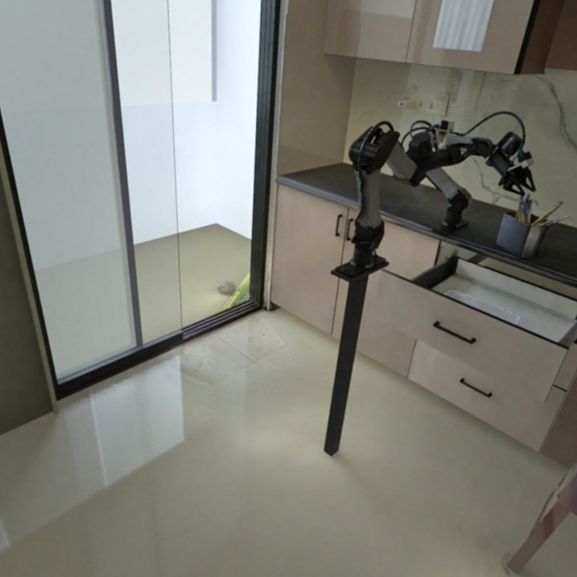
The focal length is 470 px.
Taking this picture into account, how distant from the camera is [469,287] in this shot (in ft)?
6.313

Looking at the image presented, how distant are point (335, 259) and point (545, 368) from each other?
1212 mm

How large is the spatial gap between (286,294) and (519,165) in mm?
1439

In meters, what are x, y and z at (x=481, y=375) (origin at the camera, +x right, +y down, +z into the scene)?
(0.825, 0.374, 2.023)

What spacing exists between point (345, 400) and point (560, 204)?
104.4 cm

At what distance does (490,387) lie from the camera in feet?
6.588

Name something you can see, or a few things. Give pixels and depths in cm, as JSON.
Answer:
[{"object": "dark grey chopstick container", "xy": [529, 239], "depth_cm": 170.2}, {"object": "brown stool", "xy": [564, 497], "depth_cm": 140.2}, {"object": "open drawer", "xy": [544, 340], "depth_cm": 134.4}]

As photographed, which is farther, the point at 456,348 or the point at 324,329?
the point at 324,329

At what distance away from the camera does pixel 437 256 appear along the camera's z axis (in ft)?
6.613

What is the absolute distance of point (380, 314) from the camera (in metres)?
1.730

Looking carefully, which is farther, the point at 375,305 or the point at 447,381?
the point at 447,381

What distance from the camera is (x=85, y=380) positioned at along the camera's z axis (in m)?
2.163

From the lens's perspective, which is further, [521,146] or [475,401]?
[475,401]

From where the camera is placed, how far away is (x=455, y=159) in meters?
1.518

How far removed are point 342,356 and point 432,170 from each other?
2.721ft

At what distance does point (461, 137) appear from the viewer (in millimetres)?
1800

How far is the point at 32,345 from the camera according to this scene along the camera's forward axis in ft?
6.079

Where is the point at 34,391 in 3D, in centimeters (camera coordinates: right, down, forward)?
(-105.0, 42.8, 193.8)
